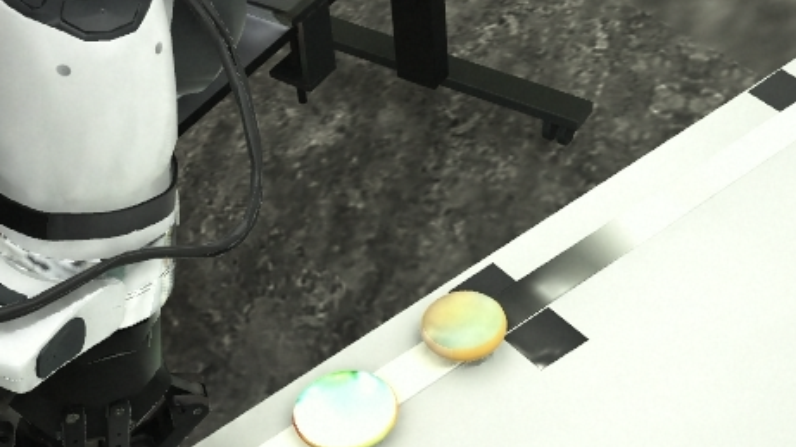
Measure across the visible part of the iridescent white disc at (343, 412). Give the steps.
Real size ≈ 7.1 cm
Edges: (293, 412), (396, 412)
Apparent size = 396 - 293 = 103 px
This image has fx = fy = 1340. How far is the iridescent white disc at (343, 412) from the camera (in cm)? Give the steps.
Depth = focal length * real size / apparent size = 1340 * 7.1 / 103 = 92.4 cm
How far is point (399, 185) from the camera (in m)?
2.282
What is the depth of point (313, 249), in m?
2.168
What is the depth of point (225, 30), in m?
0.677
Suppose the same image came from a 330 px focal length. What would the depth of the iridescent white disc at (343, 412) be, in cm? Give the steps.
Depth = focal length * real size / apparent size = 330 * 7.1 / 103 = 22.7 cm
